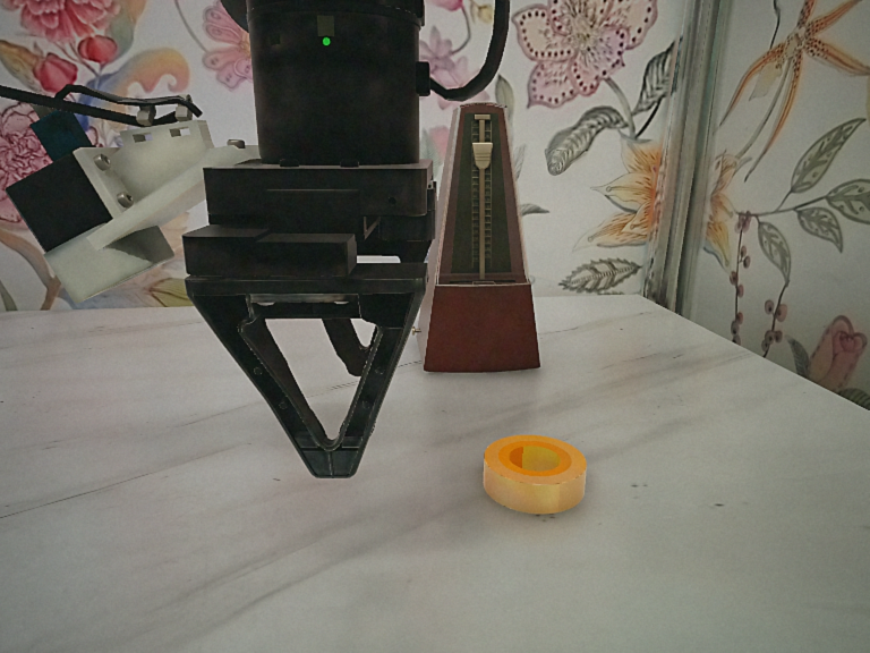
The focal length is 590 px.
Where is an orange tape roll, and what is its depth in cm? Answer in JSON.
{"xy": [532, 485], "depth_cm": 27.5}
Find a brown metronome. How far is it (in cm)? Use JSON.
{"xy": [496, 337], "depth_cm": 45.3}
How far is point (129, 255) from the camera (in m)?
0.212
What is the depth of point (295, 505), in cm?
28.7
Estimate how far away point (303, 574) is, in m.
0.240
